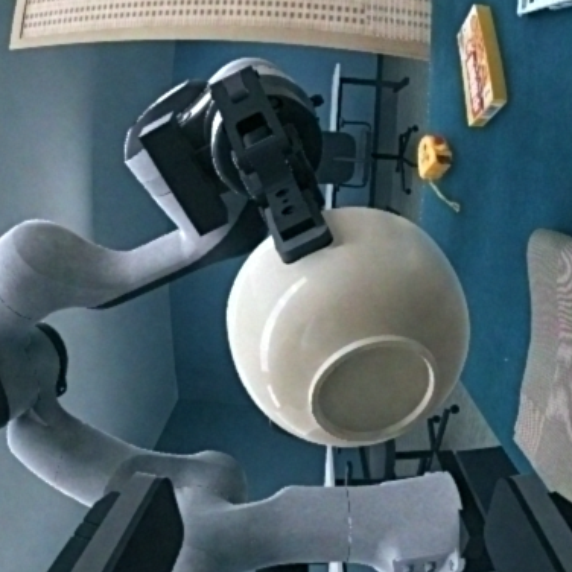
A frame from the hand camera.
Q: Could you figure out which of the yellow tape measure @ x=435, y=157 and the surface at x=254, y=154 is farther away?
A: the yellow tape measure @ x=435, y=157
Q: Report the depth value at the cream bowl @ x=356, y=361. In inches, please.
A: ~5.8 inches
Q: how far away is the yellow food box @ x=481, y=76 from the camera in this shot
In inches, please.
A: ~16.1 inches
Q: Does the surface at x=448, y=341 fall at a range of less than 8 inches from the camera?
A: yep
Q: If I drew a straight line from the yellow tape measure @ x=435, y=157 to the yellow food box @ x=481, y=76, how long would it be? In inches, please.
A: ~7.0 inches
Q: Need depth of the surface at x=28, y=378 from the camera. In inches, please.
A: ~18.2 inches
